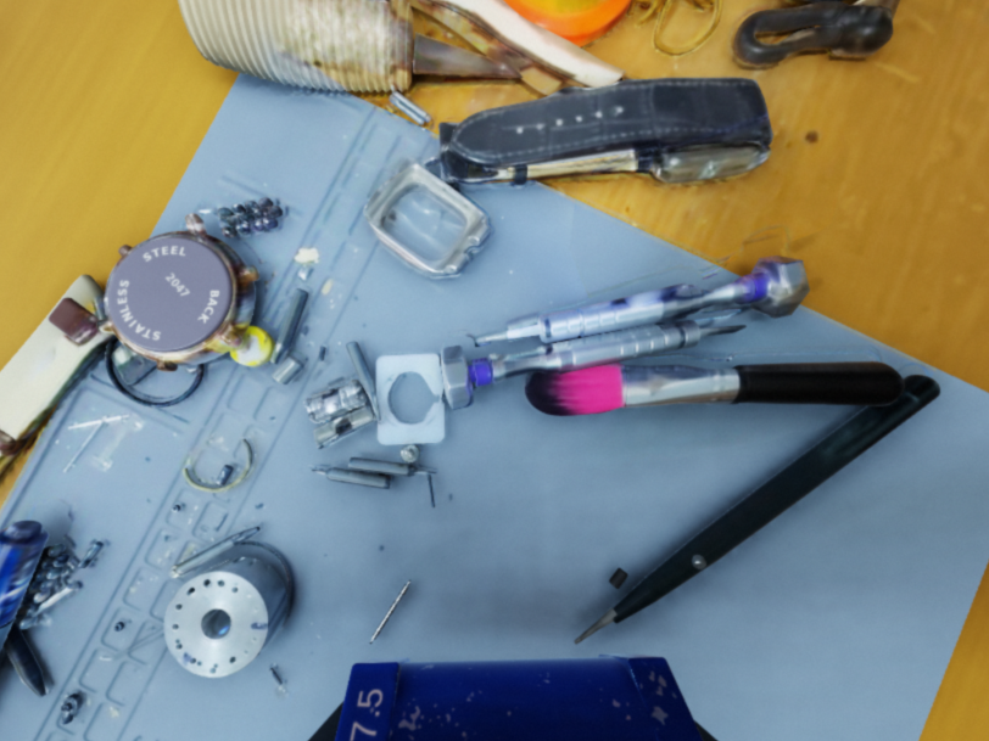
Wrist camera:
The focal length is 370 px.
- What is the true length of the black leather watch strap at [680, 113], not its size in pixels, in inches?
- 4.5 in.
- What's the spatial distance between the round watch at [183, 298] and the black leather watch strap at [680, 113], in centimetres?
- 17.7 cm.
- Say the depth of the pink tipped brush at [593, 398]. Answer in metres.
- 0.126 m.
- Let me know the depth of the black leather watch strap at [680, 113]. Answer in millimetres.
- 127 mm.
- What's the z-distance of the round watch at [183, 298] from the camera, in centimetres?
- 11.9 cm.
